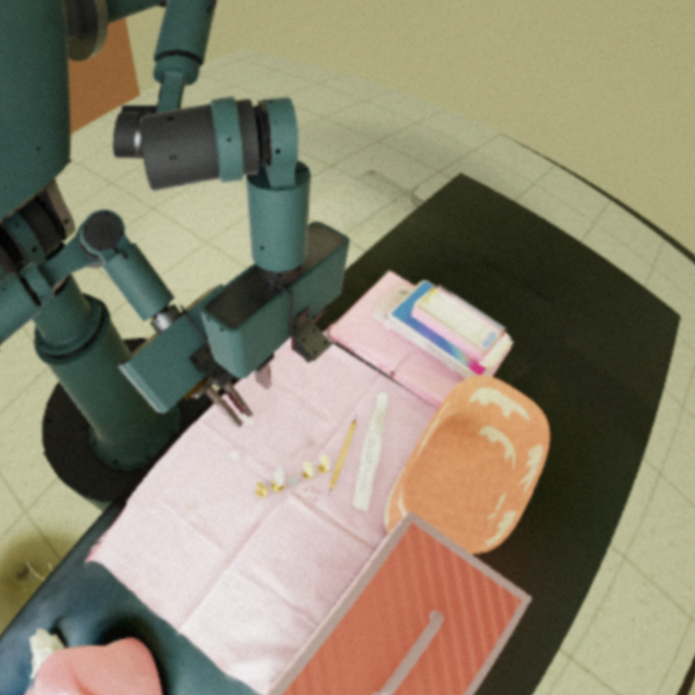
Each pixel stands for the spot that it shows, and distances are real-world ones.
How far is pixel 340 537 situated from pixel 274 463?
0.426 feet

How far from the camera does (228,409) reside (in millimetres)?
557

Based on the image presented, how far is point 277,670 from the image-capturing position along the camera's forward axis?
441 millimetres

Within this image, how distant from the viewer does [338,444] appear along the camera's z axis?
61.7 centimetres

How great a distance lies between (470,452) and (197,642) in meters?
0.436

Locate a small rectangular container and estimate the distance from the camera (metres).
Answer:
[471, 327], 0.659 metres

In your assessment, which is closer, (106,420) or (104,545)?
(104,545)

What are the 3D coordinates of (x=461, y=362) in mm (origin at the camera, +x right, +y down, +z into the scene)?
(159, 18, 639)

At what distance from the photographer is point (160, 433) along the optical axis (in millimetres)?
1054

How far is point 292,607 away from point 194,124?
19.77 inches

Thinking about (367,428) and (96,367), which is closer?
(367,428)

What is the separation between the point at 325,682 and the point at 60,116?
2.271ft

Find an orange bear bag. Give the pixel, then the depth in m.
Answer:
(447, 473), 0.600 m

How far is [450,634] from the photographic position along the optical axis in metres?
0.350

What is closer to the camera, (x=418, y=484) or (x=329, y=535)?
(x=329, y=535)

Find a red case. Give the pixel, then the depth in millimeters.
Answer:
(364, 681), 320 millimeters

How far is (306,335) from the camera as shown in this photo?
0.448 metres

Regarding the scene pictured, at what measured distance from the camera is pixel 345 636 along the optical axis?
342 millimetres

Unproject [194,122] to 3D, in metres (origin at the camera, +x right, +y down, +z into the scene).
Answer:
(-0.091, -0.143, 0.260)

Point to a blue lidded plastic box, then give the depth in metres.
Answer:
(421, 337), 0.657 metres

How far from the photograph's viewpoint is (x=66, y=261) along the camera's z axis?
0.474 metres
